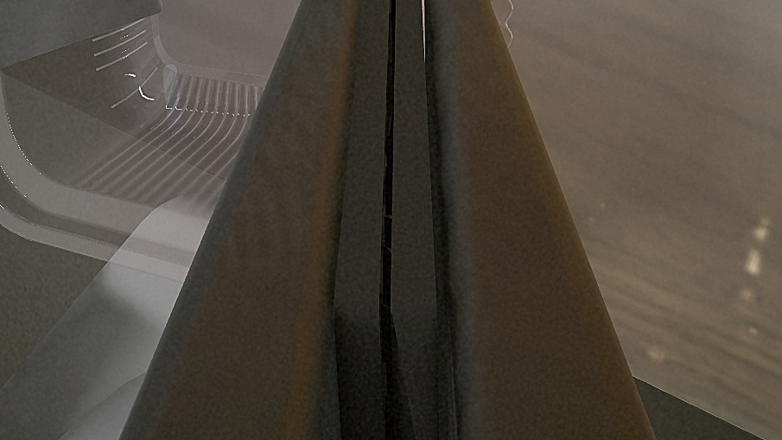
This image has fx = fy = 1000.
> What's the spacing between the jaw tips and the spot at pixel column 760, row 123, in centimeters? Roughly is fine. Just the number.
12
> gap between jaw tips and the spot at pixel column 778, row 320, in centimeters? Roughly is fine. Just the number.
14
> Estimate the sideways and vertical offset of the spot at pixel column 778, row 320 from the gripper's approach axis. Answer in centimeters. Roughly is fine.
right: 8, down: 9
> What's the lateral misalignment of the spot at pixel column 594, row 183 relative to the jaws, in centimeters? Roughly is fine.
right: 4
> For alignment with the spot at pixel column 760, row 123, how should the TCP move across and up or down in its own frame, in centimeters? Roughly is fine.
right: 7, down: 5
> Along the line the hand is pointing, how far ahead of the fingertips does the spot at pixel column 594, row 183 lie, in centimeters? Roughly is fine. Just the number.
10
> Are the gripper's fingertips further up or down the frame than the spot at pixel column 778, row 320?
up
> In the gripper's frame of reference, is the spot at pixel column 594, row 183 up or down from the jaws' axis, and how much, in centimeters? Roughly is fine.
down: 7
